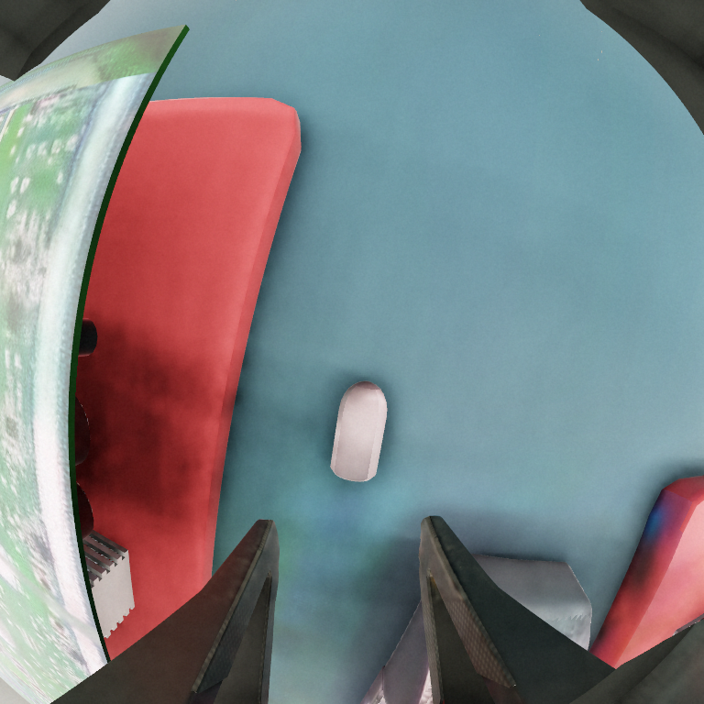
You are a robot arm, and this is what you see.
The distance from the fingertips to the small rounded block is 4 cm.
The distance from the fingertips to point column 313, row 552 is 6 cm.
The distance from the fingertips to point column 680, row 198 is 21 cm.
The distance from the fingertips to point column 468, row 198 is 12 cm.
